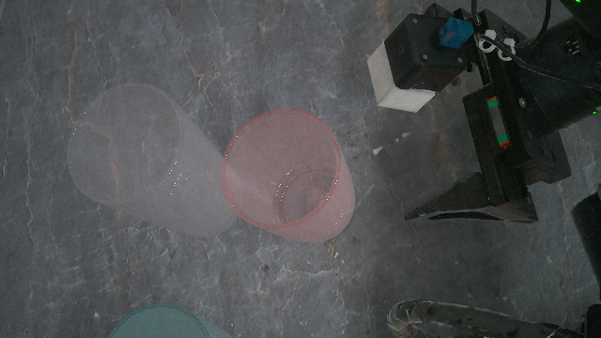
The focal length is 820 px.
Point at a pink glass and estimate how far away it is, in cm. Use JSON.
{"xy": [302, 168], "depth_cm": 63.0}
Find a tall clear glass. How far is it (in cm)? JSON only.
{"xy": [112, 138], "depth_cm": 58.1}
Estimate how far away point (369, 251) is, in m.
0.605
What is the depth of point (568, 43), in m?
0.458
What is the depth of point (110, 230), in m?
0.677
